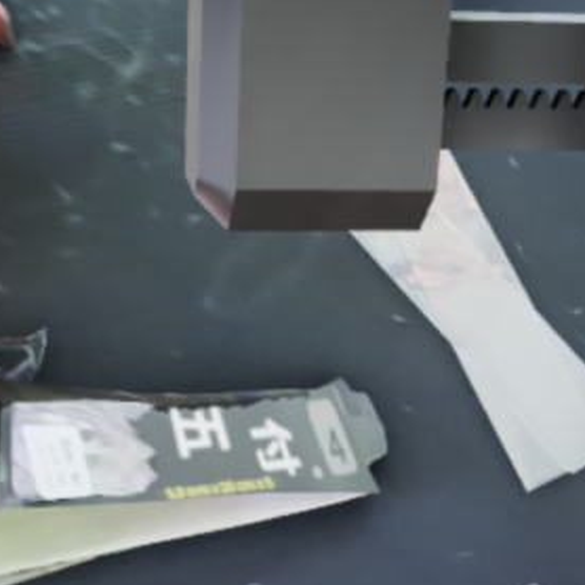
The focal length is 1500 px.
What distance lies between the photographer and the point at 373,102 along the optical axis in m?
0.243

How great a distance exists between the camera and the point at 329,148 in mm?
244

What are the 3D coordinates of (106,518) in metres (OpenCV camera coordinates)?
(-0.070, 0.085, 0.557)

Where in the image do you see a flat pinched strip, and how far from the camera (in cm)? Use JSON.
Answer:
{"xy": [520, 352], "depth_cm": 63.2}

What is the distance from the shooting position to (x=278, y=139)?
0.242 meters

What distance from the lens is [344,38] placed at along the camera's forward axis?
239 mm

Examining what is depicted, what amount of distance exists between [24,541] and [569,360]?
240 millimetres

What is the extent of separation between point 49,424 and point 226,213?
304mm

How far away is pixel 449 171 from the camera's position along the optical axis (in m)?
0.680

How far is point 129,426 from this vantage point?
0.551m

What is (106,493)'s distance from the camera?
531 mm

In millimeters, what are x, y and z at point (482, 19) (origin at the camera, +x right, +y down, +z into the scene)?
(31, -44, 248)

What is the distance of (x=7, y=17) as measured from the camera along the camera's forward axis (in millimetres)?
683
